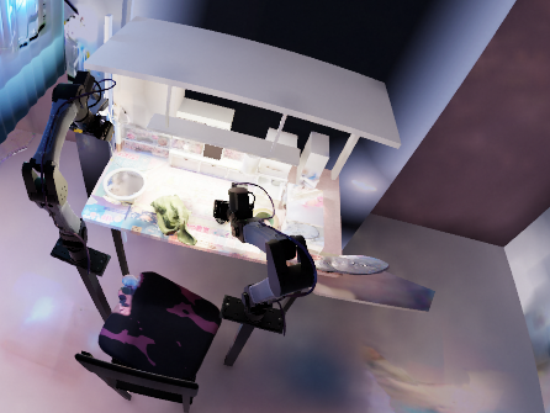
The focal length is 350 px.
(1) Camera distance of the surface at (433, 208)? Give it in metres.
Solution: 2.41m
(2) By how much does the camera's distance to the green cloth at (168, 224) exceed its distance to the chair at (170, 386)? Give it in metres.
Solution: 0.39m
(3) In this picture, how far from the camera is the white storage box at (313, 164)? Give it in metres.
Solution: 1.41m
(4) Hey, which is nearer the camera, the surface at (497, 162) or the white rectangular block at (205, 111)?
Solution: the white rectangular block at (205, 111)
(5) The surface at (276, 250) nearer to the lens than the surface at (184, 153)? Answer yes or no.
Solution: yes
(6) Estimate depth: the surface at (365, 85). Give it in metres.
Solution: 1.17m
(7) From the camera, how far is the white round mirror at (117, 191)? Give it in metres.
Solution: 1.20m
